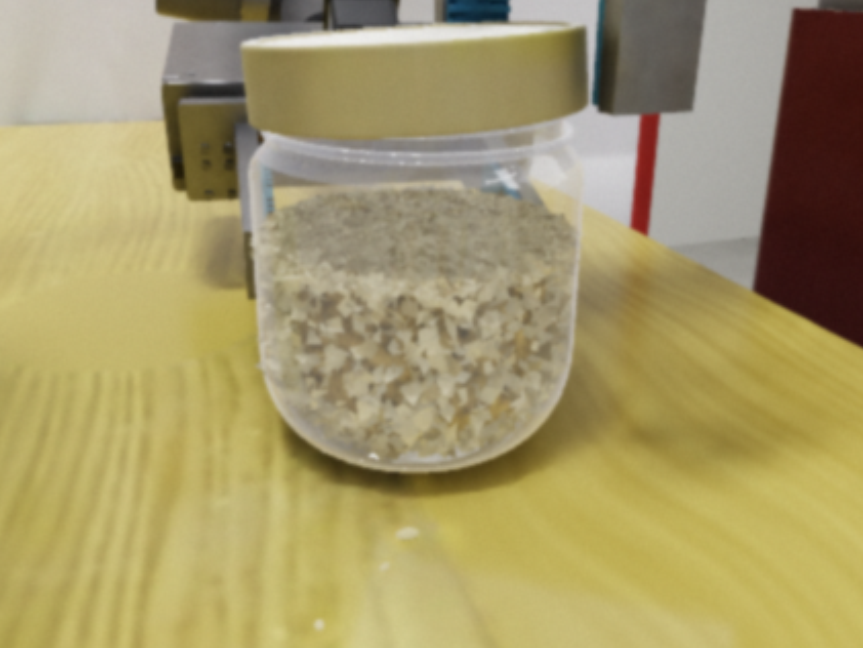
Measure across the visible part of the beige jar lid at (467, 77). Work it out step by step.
Real size ≈ 7.5 cm
Endpoints: (246, 89), (587, 72)
Size in pixels = √((587 - 246)² + (89 - 72)²) = 341 px
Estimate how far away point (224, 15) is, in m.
0.472
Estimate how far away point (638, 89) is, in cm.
17.7
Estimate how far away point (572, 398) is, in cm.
24.4
